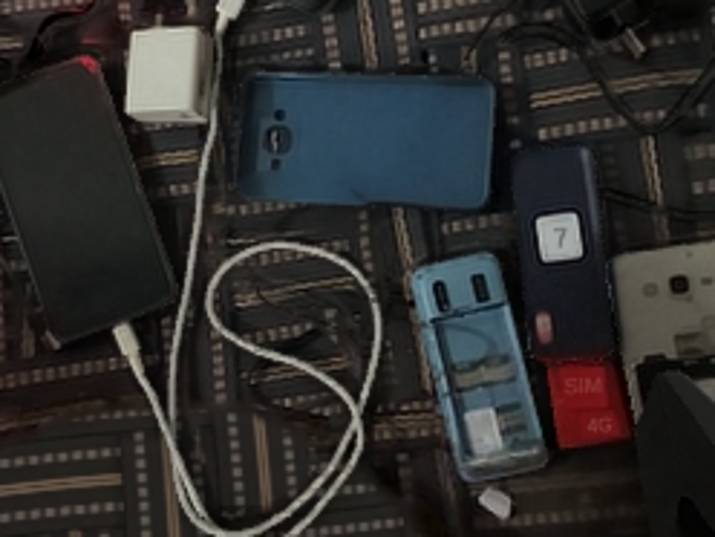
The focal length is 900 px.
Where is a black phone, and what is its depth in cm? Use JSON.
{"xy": [36, 137], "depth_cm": 52.7}
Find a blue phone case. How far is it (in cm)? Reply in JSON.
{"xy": [283, 145], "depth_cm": 51.9}
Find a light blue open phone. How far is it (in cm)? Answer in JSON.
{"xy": [436, 298], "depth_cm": 50.4}
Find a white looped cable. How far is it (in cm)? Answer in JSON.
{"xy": [180, 466], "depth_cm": 50.4}
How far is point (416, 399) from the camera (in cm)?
51.7
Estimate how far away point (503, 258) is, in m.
0.511
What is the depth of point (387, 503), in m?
0.512
